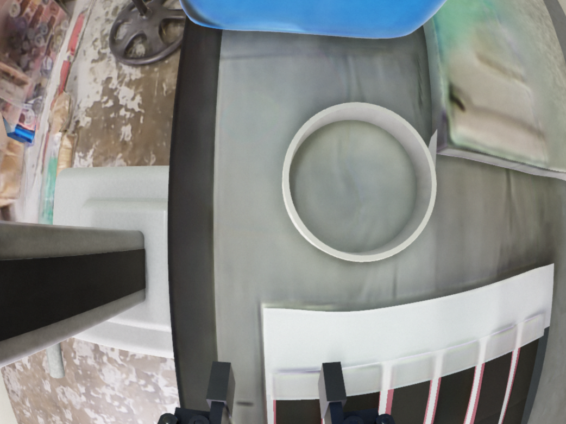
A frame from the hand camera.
The forward distance from the fingertips along the tool axis to the black strip seen at [305, 422] is 0.007 m.
For the tool tip to get to the flat square slab seen at [523, 84], move it 0.178 m to the right, 0.110 m up and 0.108 m forward.
The gap from the gripper tips to pixel [422, 141] is around 0.136 m.
Measured from the fingertips, the cream masking tape roll seen at [351, 112] is 0.136 m away.
To reach the black strip seen at [305, 422], the hand has to go right.
The up/down move of the end effector in its own frame that lines it up with the black strip seen at [305, 422] is 0.077 m down.
